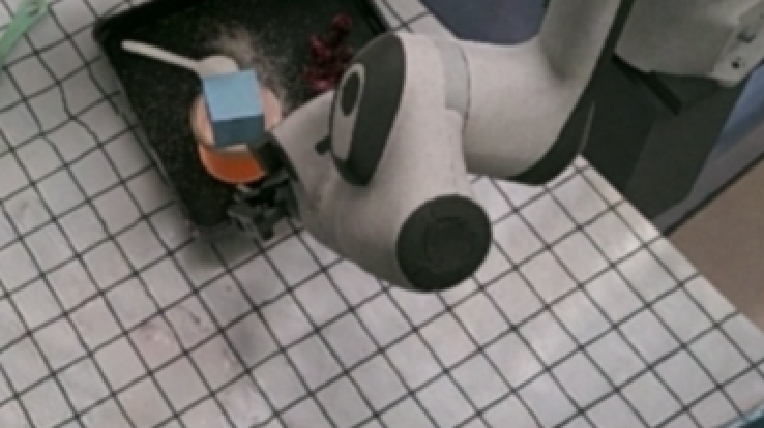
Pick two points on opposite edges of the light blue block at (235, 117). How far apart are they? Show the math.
True span ≈ 6.8 cm
Edge pixels: (228, 72), (240, 144)
Apparent span = √((240 − 228)² + (144 − 72)²) = 73 px
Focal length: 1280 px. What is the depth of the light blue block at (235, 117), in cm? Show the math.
Depth = focal length × true span / apparent span = 1280 × 6.8 / 73 = 119.2 cm
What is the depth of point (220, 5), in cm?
137.5
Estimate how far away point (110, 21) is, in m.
1.338
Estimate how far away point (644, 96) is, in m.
1.286
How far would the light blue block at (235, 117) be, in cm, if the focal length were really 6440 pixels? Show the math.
Depth = focal length × true span / apparent span = 6440 × 6.8 / 73 = 599.9 cm
